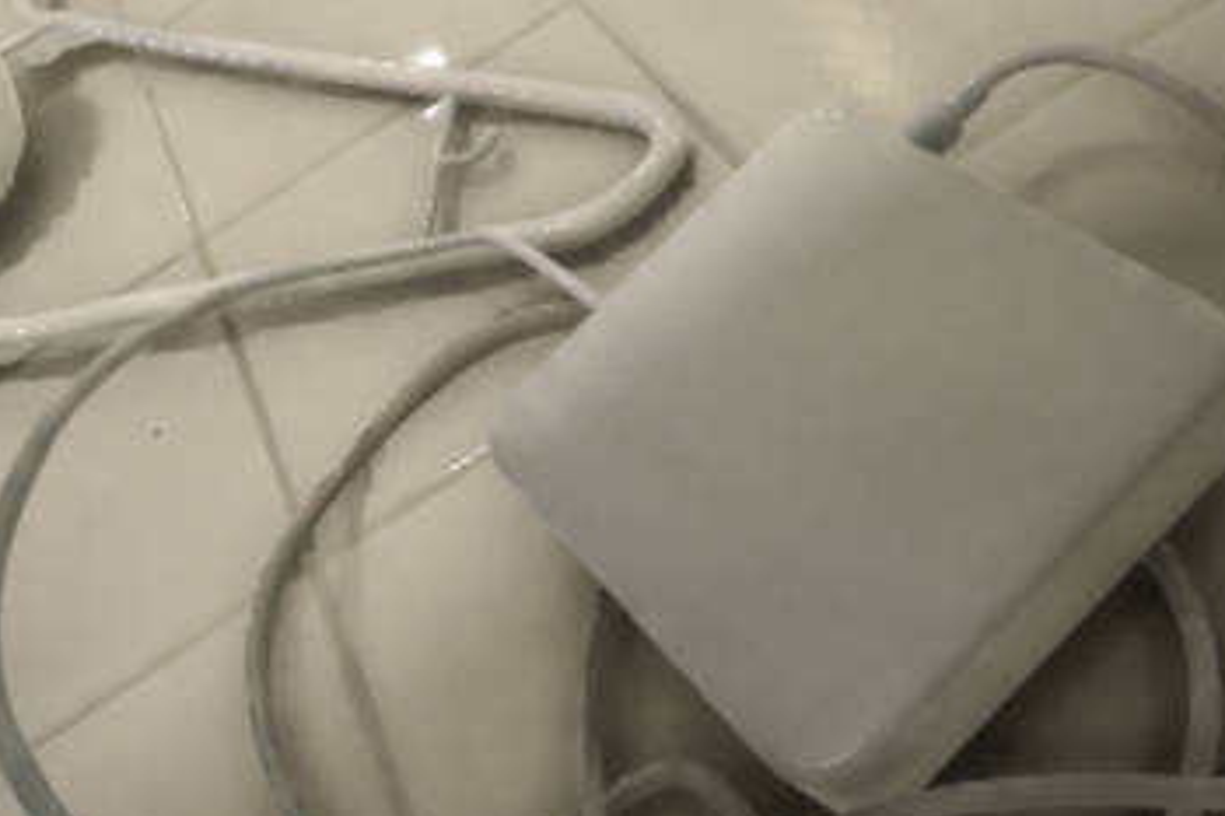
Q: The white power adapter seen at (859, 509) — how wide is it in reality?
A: around 78 millimetres
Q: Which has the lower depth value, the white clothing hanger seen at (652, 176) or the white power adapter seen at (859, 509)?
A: the white power adapter
